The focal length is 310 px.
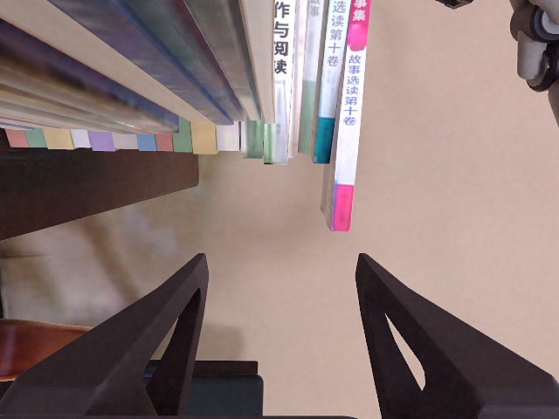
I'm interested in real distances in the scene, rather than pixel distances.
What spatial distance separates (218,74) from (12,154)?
0.30 m

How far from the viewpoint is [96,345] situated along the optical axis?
2.84 inches

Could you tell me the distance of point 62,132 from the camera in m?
0.28

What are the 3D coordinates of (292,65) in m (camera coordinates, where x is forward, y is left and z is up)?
(0.257, -0.010, 0.119)

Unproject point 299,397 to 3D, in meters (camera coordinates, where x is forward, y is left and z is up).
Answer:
(1.085, -0.069, -0.657)

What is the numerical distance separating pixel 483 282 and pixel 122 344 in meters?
1.20

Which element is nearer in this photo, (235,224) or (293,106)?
(293,106)

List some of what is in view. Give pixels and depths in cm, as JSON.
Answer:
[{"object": "thin book", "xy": [294, 131], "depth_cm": 27.8}, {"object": "dark blue book", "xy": [106, 16], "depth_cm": 5.4}]

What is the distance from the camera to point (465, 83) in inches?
36.08

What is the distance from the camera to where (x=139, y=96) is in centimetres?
12.6

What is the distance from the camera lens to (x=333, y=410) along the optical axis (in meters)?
1.09

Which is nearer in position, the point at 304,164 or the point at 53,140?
the point at 53,140

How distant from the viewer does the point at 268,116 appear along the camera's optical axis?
16.1 centimetres

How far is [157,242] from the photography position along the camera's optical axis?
995mm

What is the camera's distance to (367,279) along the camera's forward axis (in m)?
0.12

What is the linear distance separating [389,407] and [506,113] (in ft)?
3.62

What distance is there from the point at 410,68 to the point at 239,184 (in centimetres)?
61.0

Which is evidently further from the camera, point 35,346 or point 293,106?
point 35,346
